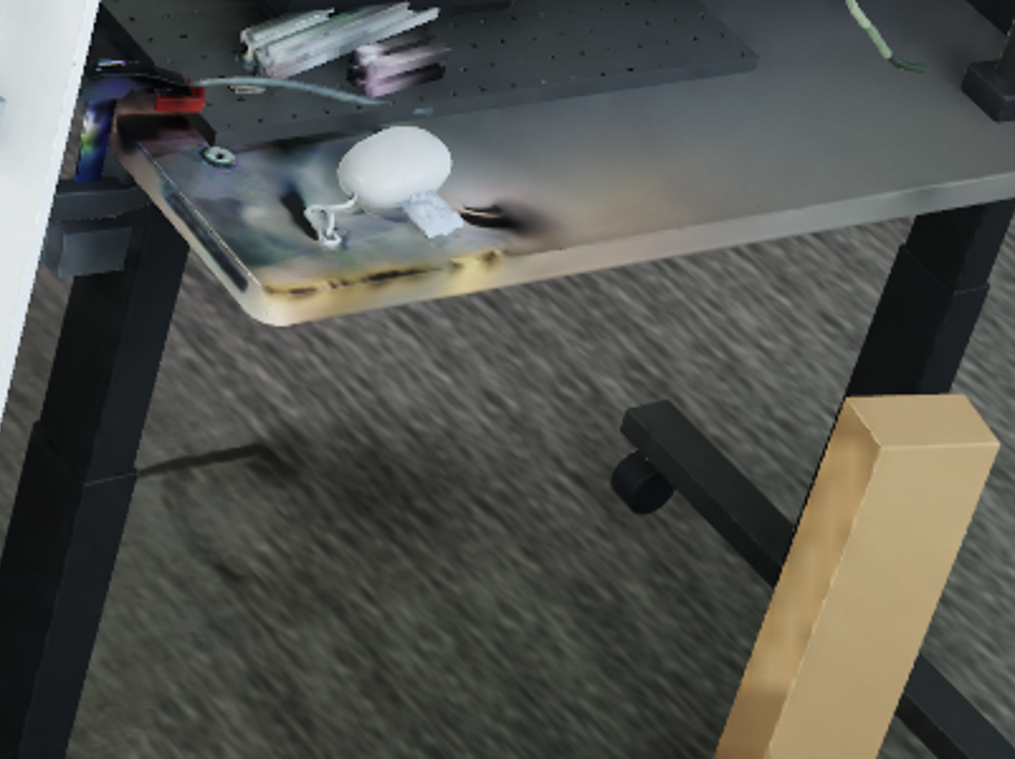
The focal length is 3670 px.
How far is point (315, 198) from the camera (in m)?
2.343
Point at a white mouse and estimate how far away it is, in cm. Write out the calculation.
Pixel: (388, 173)
Opposite edges: (355, 144), (390, 207)
Apparent size = √((390 - 355)² + (207 - 144)²) = 72 px
Real size ≈ 4.8 cm
Depth = focal length × real size / apparent size = 3670 × 4.8 / 72 = 244.7 cm
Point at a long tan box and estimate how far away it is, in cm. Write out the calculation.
Pixel: (823, 656)
Opposite edges: (787, 557), (933, 611)
Apparent size = √((933 - 787)² + (611 - 557)²) = 156 px
Real size ≈ 13.7 cm
Depth = focal length × real size / apparent size = 3670 × 13.7 / 156 = 322.3 cm
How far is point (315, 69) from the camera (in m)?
2.450
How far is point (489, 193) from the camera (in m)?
2.406
